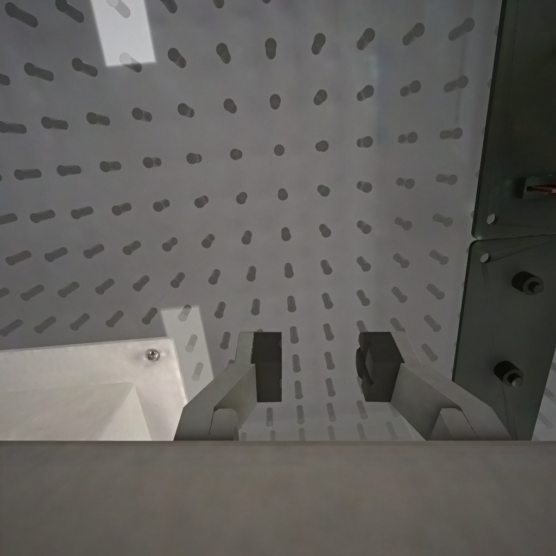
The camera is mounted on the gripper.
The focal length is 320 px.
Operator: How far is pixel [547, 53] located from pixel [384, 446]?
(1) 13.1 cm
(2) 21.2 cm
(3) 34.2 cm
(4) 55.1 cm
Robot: (2)
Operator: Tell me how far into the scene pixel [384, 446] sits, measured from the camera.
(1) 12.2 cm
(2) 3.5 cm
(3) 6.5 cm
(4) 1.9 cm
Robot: (3)
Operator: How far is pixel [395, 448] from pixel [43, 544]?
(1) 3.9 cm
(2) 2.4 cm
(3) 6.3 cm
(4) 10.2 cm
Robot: (3)
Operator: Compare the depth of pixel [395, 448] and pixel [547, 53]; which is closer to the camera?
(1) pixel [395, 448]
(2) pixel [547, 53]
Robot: (1)
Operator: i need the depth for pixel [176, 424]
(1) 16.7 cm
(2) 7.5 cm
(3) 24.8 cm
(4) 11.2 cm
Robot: (3)
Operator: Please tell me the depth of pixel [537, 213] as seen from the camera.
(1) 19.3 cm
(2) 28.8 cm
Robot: (1)
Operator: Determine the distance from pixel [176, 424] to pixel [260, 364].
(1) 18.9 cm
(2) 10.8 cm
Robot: (1)
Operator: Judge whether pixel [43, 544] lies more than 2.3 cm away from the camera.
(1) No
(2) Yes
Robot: (2)
